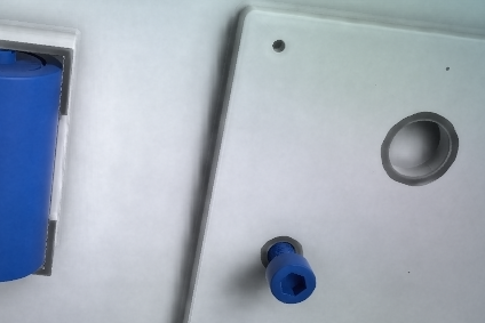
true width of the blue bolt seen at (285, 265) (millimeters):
12
